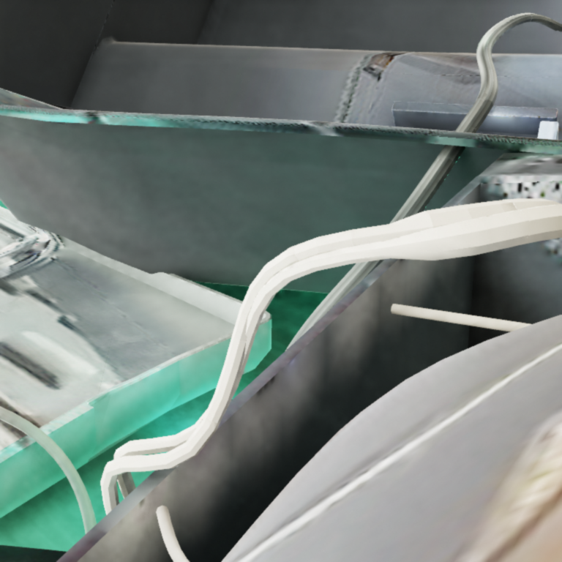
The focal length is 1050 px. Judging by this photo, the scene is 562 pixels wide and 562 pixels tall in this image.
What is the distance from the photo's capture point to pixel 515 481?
0.322 feet

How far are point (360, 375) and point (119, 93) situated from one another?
33.7 cm

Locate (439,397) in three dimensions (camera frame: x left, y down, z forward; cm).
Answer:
(-2.3, 1.7, 15.2)

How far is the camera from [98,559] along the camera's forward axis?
7.02 inches

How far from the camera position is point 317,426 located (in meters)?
0.25

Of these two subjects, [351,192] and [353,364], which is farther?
[351,192]

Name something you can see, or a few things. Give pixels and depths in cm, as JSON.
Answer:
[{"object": "white cord", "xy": [530, 224], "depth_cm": 16.5}, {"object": "grey cable", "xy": [483, 60], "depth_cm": 41.1}]

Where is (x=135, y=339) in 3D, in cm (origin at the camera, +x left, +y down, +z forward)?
(6.1, 2.5, 44.3)

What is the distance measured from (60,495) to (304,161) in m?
0.15

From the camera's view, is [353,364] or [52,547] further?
[52,547]

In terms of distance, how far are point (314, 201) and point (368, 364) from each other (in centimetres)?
13.5

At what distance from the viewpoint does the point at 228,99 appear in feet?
1.77

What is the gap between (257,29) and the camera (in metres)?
0.70

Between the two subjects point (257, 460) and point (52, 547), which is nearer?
point (257, 460)

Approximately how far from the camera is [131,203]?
42.8cm

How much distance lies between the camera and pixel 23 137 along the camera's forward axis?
41.8 centimetres

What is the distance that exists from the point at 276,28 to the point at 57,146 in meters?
0.33

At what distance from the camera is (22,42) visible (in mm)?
519
